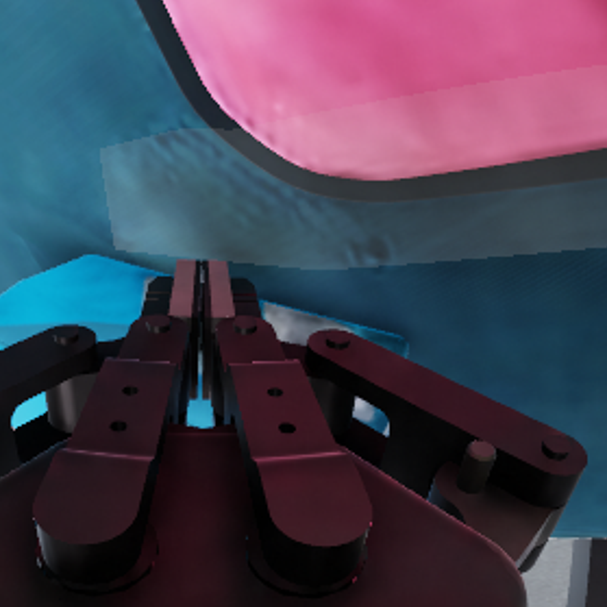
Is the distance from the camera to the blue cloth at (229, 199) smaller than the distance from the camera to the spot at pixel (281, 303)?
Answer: yes
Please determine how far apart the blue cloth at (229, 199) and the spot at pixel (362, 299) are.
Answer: 50 millimetres
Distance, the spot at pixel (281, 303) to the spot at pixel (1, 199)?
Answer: 113 millimetres
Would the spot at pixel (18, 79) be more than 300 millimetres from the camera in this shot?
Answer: no
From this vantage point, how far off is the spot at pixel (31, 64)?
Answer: 143 millimetres
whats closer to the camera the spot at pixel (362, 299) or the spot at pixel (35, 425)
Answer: the spot at pixel (35, 425)
